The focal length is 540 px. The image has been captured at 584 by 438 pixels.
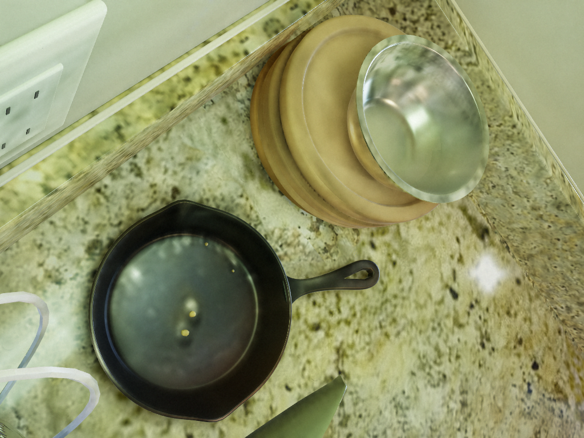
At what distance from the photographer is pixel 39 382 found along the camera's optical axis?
14.60 inches

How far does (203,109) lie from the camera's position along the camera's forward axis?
1.557 feet

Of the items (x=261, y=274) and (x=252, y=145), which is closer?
(x=261, y=274)

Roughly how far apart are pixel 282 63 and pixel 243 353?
245 mm

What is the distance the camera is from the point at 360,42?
0.483 m

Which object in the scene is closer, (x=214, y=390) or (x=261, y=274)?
(x=214, y=390)

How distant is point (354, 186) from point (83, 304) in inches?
9.05

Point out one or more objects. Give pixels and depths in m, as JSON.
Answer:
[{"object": "silver metal bowl", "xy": [435, 129], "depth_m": 0.484}, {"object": "small black frying pan", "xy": [230, 304], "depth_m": 0.446}]

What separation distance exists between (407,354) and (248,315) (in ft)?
0.589

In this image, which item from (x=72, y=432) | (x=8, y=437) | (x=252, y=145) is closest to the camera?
(x=8, y=437)

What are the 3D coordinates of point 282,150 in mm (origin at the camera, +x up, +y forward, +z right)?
(55, 437, -8)

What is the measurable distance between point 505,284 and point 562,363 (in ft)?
0.415

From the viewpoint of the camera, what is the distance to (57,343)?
38.1 centimetres

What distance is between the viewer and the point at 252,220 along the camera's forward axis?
47.7 cm

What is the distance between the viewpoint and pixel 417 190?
0.405 metres

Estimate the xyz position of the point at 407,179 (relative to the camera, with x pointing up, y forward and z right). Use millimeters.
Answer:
(34, 467, 100)

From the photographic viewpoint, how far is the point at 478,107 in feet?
1.506

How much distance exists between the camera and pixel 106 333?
0.392 meters
